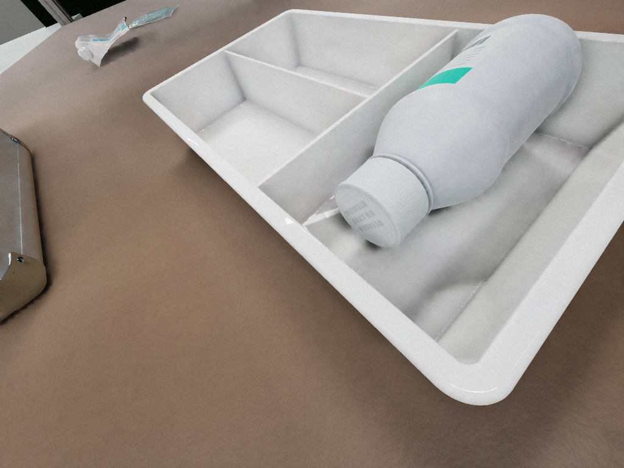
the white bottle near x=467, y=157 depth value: 0.067 m
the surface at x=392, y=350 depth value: 0.080 m
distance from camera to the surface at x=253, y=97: 0.183 m
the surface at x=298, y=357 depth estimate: 0.086 m
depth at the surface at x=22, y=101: 0.375 m
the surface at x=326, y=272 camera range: 0.058 m
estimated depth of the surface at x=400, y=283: 0.089 m
